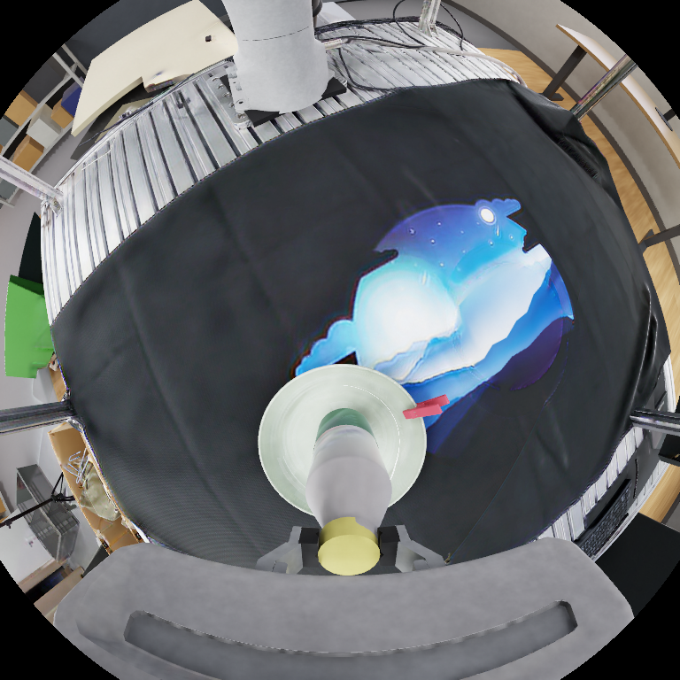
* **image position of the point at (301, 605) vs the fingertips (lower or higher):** Lower.
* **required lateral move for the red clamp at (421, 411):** Right.
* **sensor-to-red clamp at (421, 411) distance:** 12 inches.
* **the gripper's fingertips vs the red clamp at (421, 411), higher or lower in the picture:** Lower.
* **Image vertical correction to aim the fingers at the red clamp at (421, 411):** Up.
